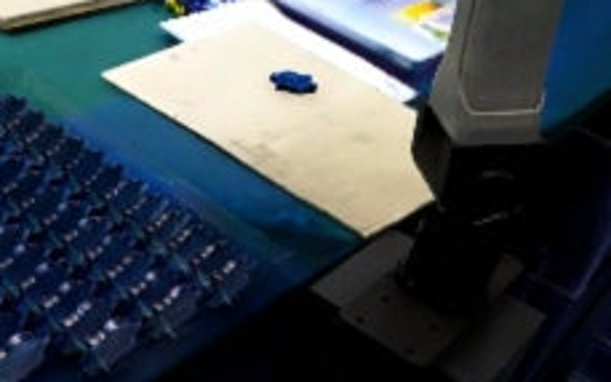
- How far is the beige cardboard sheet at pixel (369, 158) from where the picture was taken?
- roughly 93.4 cm
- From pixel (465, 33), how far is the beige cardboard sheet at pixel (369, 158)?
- roughly 29.5 cm
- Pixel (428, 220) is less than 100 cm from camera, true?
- yes
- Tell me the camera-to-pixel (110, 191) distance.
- roughly 71.0 cm
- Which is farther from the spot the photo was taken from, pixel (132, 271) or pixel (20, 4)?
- pixel (20, 4)
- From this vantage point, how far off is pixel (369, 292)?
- roughly 74.0 cm
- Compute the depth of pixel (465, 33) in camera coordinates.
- roughly 65.0 cm
